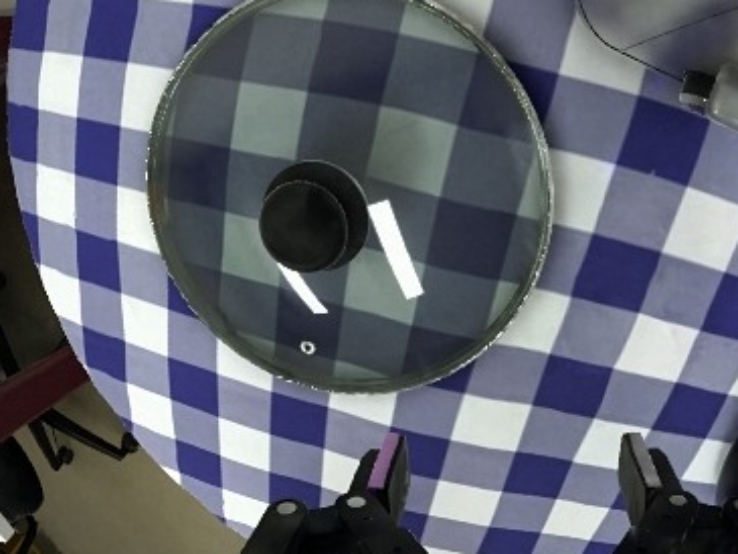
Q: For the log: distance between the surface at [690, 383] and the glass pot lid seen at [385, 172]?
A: 234 mm or so.
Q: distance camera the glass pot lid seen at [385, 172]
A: 266 mm, roughly.
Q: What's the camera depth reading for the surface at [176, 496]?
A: Close to 1649 mm.
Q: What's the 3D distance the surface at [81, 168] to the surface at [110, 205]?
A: That's roughly 35 mm.
